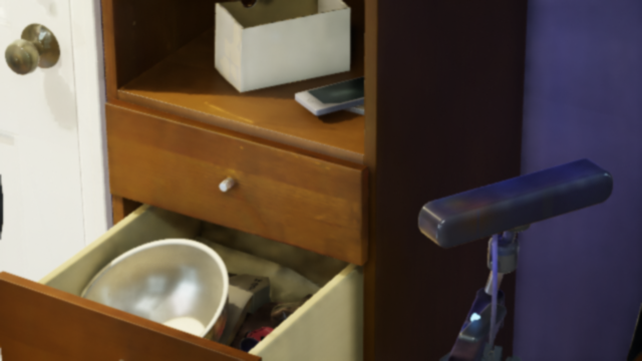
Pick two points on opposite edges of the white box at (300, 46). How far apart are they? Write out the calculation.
Physical size ≈ 16.2 cm
Endpoints: (214, 46), (350, 46)
Size in the image = 350 - 214 = 136 px
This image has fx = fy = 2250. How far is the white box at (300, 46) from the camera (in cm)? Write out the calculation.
Depth = focal length · physical size / size in the image = 2250 · 16.2 / 136 = 268.0 cm
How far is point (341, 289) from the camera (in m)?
2.584
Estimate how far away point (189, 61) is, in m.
2.728
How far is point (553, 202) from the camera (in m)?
1.840
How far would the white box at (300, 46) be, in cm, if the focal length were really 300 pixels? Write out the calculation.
Depth = focal length · physical size / size in the image = 300 · 16.2 / 136 = 35.7 cm
